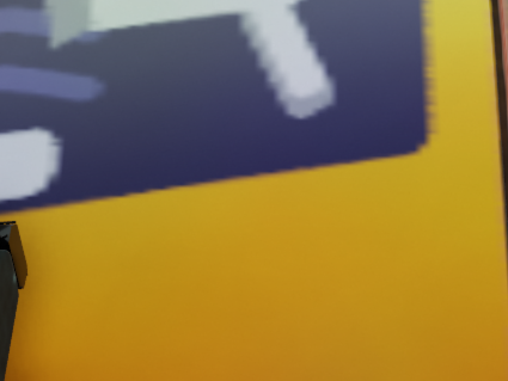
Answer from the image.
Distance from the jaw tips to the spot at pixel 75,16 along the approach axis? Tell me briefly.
Something like 2.7 cm.

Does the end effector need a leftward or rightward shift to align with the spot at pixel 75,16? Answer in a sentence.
That's left.

